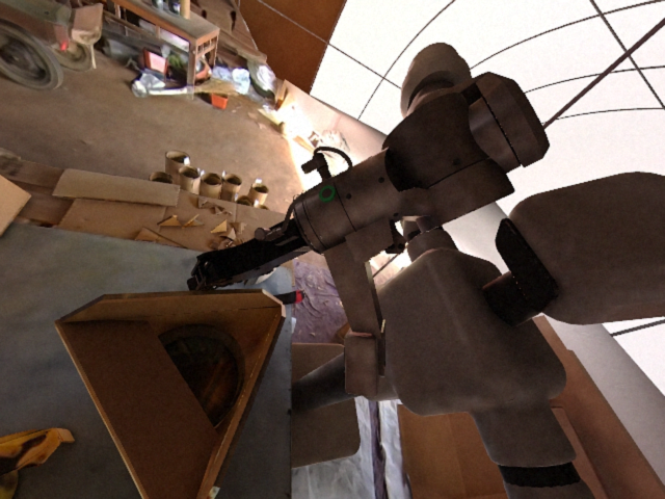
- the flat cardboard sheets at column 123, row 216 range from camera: 27 in.
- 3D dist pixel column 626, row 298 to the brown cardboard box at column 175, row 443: 16 in.
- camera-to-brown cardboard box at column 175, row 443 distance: 8 in.
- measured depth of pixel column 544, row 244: 10 in.
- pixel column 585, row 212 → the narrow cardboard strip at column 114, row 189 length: 42 in.
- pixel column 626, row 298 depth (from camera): 8 in.
